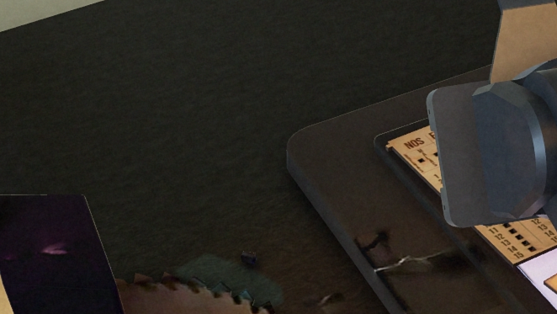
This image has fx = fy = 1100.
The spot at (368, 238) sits 63.2 cm from the camera.
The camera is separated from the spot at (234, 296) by 63.0 cm.
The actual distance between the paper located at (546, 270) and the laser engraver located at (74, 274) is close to 24.3 cm.
